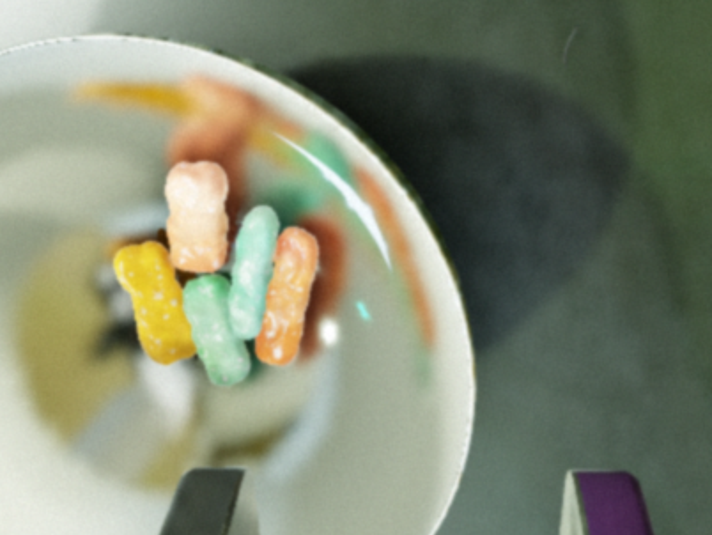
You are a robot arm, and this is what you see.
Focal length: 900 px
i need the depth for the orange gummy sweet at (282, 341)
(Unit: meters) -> Depth: 0.214 m.
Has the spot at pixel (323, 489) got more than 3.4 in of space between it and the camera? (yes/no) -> Yes
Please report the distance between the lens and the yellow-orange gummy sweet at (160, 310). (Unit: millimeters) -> Maybe 217 mm.
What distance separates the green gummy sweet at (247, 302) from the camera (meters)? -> Its depth is about 0.214 m.
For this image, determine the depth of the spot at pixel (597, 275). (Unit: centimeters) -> Depth: 20.7 cm.
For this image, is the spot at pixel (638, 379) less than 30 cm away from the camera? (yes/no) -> Yes
